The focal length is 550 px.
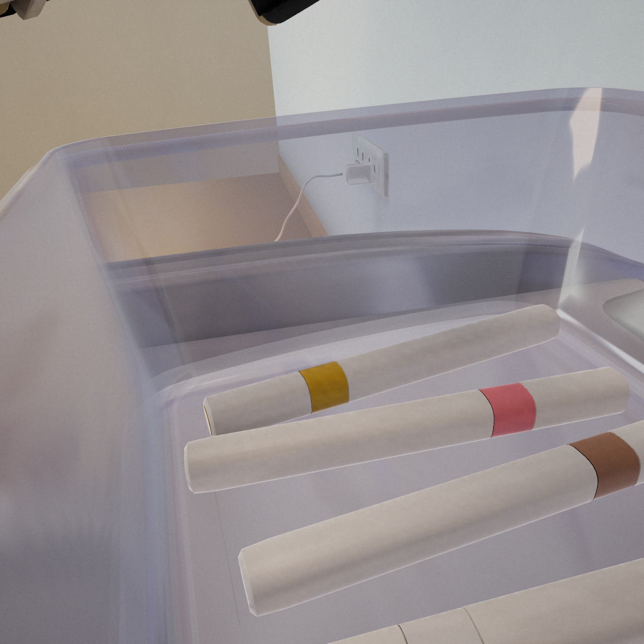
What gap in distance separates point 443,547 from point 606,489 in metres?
0.04

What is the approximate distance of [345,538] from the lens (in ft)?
0.36

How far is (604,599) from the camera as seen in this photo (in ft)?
0.32

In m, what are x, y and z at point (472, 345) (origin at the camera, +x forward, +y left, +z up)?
(0.178, -0.049, -0.008)

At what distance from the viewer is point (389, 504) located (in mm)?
118

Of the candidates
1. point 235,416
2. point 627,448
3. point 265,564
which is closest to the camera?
point 265,564

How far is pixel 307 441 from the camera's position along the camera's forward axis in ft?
0.46

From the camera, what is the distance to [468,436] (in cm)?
14.7

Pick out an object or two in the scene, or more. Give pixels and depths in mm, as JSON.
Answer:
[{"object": "white marker", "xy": [497, 507], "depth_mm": 118}]

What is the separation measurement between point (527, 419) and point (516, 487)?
0.03 meters

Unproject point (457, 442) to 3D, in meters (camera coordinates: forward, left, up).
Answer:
(0.148, -0.037, -0.033)

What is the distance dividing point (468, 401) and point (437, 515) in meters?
0.04

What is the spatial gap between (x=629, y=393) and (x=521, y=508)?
58 millimetres

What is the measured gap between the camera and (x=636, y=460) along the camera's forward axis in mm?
128

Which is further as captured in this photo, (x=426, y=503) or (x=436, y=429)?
(x=436, y=429)

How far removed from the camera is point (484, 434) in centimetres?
14.8

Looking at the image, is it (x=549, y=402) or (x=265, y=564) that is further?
(x=549, y=402)

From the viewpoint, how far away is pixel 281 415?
16.0cm
